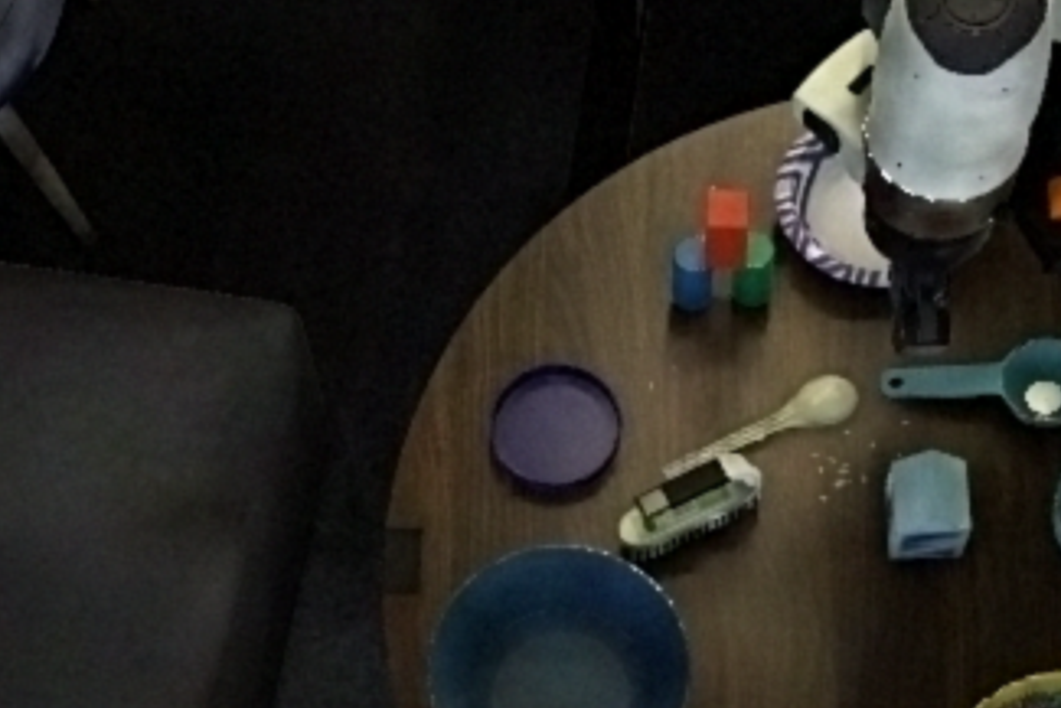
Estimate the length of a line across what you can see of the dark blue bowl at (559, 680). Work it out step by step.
Actual span: about 17.4 cm
Edges: (428, 670), (691, 670)
Span in pixels = 691 - 428 = 263 px
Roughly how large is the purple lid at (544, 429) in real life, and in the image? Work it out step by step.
Actual span: about 9.3 cm
Edges: (489, 429), (619, 429)
Span in pixels = 619 - 489 = 130 px
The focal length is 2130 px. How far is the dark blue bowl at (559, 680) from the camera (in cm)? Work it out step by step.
Depth = focal length * actual span / span in pixels = 2130 * 17.4 / 263 = 140.9 cm
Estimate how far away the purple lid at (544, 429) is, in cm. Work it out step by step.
Depth = focal length * actual span / span in pixels = 2130 * 9.3 / 130 = 152.4 cm
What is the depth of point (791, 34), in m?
2.897
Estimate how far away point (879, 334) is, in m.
1.545
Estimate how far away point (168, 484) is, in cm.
230.2
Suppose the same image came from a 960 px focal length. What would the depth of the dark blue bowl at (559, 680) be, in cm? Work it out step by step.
Depth = focal length * actual span / span in pixels = 960 * 17.4 / 263 = 63.5 cm
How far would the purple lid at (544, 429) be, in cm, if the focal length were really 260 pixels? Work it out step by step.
Depth = focal length * actual span / span in pixels = 260 * 9.3 / 130 = 18.6 cm
